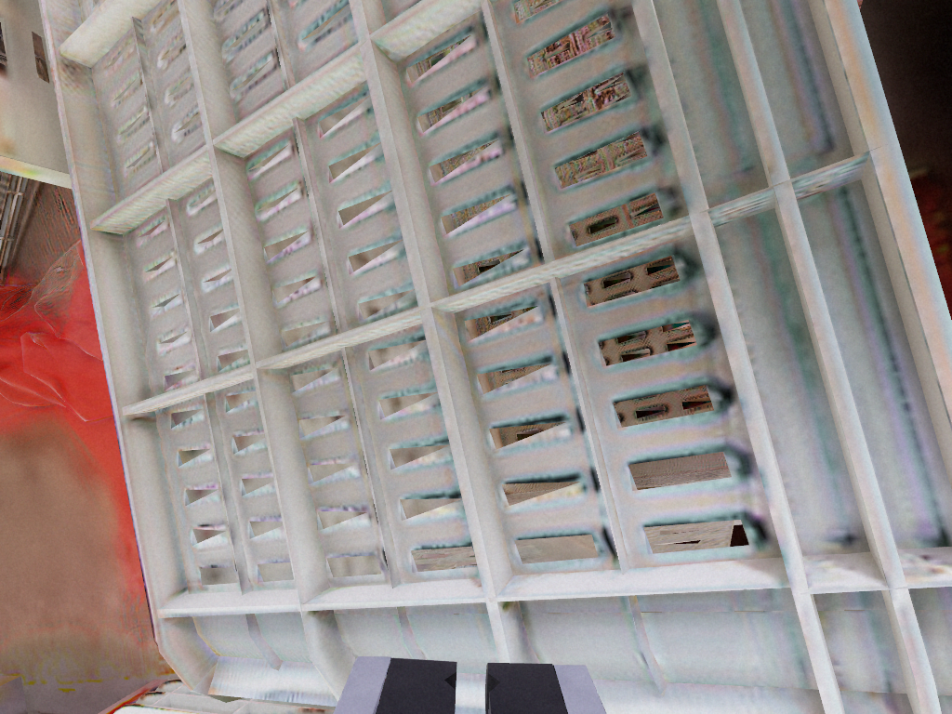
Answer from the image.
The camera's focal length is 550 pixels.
* **pre-approach fingertip alignment for the point at column 437, row 365:** 1 centimetre left, then 5 centimetres up
* **forward distance from the gripper tips along the approach axis to the point at column 437, row 365:** 7 centimetres
* **depth to the point at column 855, row 62:** 10 centimetres
* **the point at column 855, row 62 left-right relation to gripper:** Right
* **the point at column 98, row 169 side relative to gripper (left/right):** Left
* **Wrist image vertical direction from the tool axis for the point at column 98, row 169:** Up
* **hand-cam up/down offset from the gripper axis to the point at column 855, row 62:** 11 centimetres up
